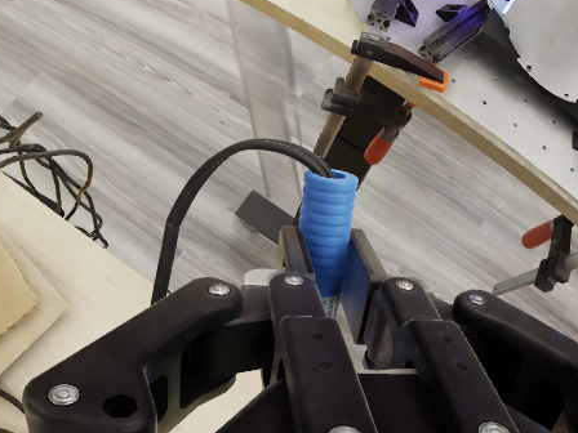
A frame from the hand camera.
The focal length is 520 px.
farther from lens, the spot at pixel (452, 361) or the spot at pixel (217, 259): The spot at pixel (217, 259)
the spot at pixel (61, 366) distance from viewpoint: 0.08 metres
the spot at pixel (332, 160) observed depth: 0.84 metres
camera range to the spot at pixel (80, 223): 1.34 metres
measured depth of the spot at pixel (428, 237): 1.47 metres
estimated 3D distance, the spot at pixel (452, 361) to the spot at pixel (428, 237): 1.42 metres
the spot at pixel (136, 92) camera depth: 1.50 metres
